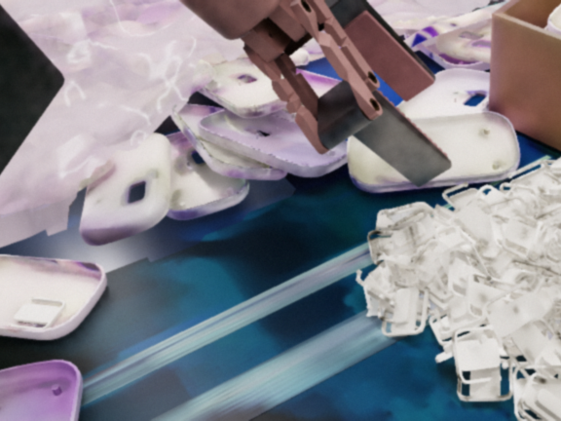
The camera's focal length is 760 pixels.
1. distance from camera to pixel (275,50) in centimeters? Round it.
31cm
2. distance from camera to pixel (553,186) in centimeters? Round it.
34cm
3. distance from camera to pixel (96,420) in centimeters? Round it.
29cm
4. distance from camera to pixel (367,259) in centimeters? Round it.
34cm
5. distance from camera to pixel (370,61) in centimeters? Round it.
39cm
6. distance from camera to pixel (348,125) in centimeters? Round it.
30cm
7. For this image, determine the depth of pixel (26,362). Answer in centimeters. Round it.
32cm
